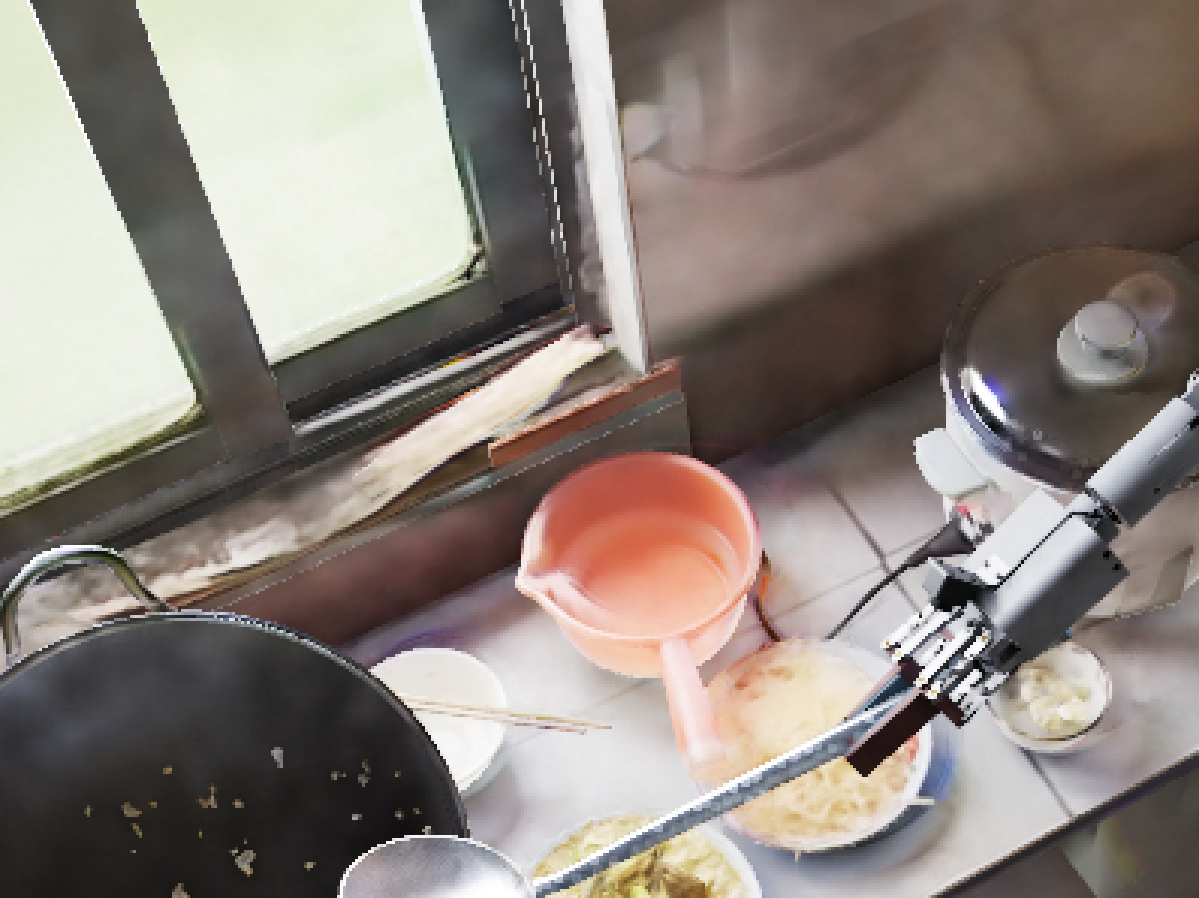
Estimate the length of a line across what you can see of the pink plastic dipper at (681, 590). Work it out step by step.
True span ≈ 16.9 cm
Opposite edges: (600, 665), (759, 521)
Span in pixels = sqrt((759 - 600)^2 + (665 - 521)^2) = 215 px
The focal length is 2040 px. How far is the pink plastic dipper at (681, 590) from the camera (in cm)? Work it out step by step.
Depth = focal length * true span / span in pixels = 2040 * 16.9 / 215 = 160.4 cm
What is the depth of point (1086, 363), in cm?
149.8
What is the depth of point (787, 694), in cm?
158.6
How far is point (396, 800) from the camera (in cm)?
136.6
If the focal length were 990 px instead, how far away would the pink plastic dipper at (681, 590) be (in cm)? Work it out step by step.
Depth = focal length * true span / span in pixels = 990 * 16.9 / 215 = 77.8 cm
